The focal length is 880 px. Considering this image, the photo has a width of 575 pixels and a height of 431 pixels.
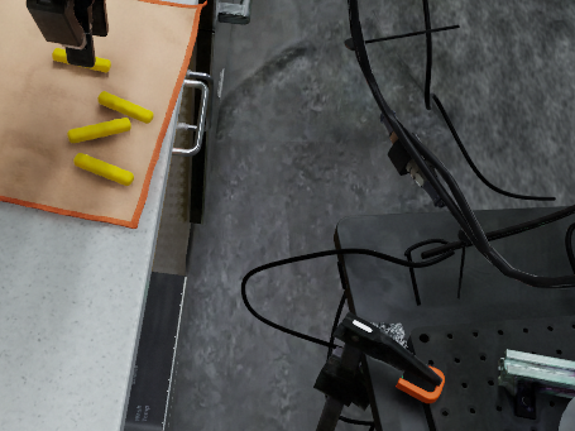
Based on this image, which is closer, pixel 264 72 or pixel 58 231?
pixel 58 231

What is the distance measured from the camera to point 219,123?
2.00m

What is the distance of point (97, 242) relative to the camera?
70.4cm

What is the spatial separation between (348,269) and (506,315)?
0.16 metres

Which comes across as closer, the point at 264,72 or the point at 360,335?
the point at 360,335

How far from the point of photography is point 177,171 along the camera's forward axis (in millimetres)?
1128

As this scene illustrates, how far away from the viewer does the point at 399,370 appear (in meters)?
0.82

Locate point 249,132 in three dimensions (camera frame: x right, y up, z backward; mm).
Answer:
(-86, 188, -1993)

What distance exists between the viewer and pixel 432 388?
30.91 inches

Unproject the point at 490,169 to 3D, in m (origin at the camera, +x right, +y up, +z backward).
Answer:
(0.457, 0.102, -2.004)

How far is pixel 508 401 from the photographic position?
79.6 centimetres

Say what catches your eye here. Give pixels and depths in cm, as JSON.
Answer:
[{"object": "loose cord", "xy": [569, 244], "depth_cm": 87.4}, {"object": "drawer handle", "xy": [204, 108], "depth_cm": 95.7}, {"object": "yellow fry", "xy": [102, 127], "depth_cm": 76.0}]

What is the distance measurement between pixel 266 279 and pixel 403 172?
122.9cm

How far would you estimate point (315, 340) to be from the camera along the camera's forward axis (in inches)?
39.41

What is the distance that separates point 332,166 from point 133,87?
1.18 m

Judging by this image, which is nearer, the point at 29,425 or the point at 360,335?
the point at 29,425

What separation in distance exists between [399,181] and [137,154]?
1255 mm

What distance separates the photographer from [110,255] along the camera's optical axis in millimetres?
697
